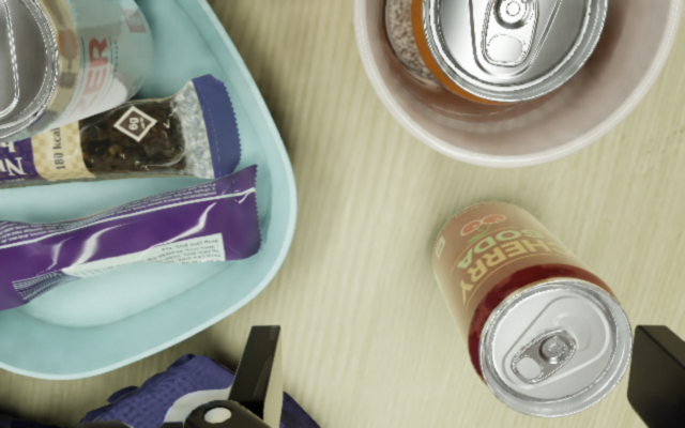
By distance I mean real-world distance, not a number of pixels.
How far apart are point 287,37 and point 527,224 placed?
136 millimetres

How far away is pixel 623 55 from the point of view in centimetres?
19.7

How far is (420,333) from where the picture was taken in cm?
33.4

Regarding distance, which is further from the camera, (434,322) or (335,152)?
(434,322)

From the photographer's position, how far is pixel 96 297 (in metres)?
0.321

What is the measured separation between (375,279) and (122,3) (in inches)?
6.83

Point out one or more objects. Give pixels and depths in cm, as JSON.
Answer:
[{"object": "purple snack bar", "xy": [133, 235], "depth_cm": 28.1}, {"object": "dark red soda can", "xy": [542, 294], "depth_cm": 22.0}]

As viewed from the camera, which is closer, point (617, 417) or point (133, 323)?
point (133, 323)

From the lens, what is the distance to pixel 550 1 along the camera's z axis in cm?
18.5

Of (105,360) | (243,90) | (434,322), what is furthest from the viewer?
(434,322)

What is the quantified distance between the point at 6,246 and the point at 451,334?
0.221 m

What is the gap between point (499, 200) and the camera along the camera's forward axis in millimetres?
315

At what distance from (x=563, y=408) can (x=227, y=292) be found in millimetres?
157

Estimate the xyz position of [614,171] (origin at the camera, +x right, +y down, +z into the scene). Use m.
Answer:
(0.134, -0.021, 0.312)

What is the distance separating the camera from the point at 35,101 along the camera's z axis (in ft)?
0.639

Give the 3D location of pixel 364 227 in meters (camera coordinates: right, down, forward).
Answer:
(0.011, 0.007, 0.318)

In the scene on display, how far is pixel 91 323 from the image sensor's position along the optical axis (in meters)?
0.325

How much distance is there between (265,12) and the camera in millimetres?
289
